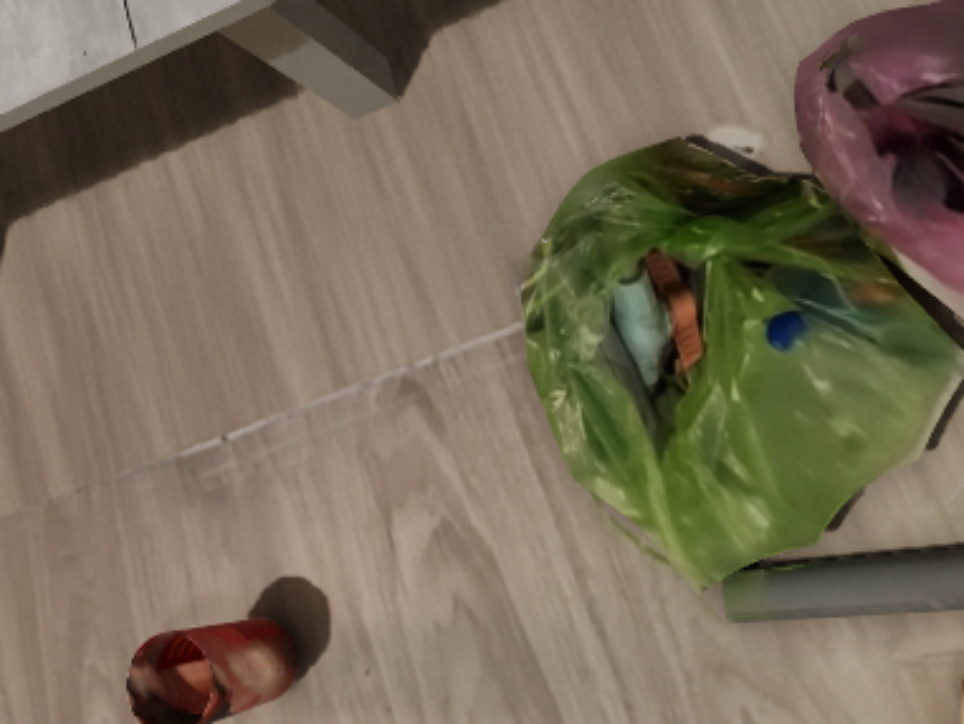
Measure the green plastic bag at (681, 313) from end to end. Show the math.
True size ≈ 24.5 cm
Edges: (574, 186), (843, 503)
Size in pixels = √((843 - 574)² + (503 - 186)²) = 416 px
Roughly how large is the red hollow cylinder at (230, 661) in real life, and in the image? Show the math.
True size ≈ 11.4 cm
Edges: (129, 699), (293, 638)
Size in pixels = √((293 - 129)² + (699 - 638)²) = 175 px
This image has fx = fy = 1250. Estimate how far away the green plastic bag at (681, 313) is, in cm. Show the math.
Distance from the camera = focal length × true size / size in pixels = 1250 × 24.5 / 416 = 73.6 cm
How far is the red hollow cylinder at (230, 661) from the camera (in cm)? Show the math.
Distance from the camera = focal length × true size / size in pixels = 1250 × 11.4 / 175 = 81.4 cm
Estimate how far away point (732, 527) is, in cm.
71.3
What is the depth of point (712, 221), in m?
0.731
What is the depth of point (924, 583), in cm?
68.4
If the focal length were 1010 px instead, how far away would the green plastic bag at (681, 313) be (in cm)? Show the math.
Distance from the camera = focal length × true size / size in pixels = 1010 × 24.5 / 416 = 59.5 cm
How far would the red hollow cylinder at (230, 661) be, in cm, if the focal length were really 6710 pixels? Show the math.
Distance from the camera = focal length × true size / size in pixels = 6710 × 11.4 / 175 = 437.1 cm
